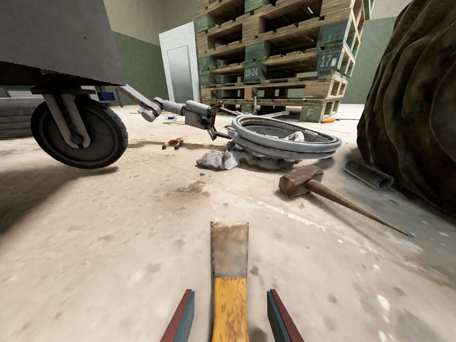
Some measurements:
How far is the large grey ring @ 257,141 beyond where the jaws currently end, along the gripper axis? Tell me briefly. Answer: Looks like 0.244 meters.
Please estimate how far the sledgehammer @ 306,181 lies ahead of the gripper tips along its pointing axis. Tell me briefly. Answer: Approx. 0.148 meters.
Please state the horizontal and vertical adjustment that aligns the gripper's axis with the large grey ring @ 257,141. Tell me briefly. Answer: Go 0.073 meters to the right and 0.210 meters up.
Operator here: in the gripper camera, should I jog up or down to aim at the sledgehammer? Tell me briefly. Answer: Shift up.
